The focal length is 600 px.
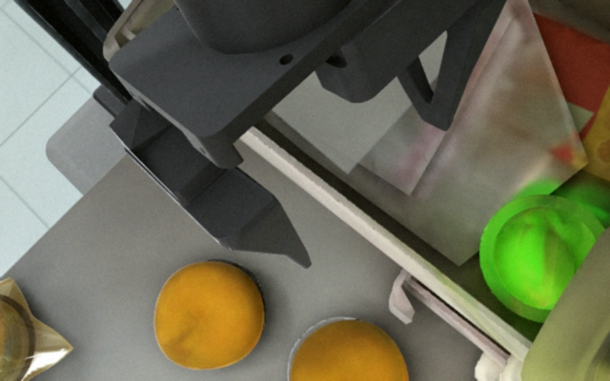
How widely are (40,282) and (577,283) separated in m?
0.433

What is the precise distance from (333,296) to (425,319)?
0.075 m

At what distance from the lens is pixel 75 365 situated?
19.42 inches

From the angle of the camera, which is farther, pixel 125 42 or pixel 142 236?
pixel 142 236

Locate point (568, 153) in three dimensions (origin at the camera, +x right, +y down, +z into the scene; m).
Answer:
(0.159, -0.022, 0.360)

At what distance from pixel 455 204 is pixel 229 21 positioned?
24.0 centimetres

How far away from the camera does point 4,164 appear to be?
4.601 feet

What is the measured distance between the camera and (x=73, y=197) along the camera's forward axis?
1.363 meters

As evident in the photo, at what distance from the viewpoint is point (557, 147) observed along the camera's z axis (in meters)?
0.361

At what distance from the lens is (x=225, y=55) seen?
167 millimetres

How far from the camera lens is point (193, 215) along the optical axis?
0.574ft

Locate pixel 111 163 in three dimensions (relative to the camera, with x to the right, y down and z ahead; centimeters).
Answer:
(-37.8, -5.3, 116.6)

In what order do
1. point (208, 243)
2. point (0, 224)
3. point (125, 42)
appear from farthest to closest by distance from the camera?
point (0, 224) > point (208, 243) > point (125, 42)

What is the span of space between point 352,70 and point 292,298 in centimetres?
34.4

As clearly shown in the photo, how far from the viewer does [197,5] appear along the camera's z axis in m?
0.155

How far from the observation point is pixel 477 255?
367 millimetres

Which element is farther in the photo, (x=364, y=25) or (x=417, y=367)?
(x=417, y=367)
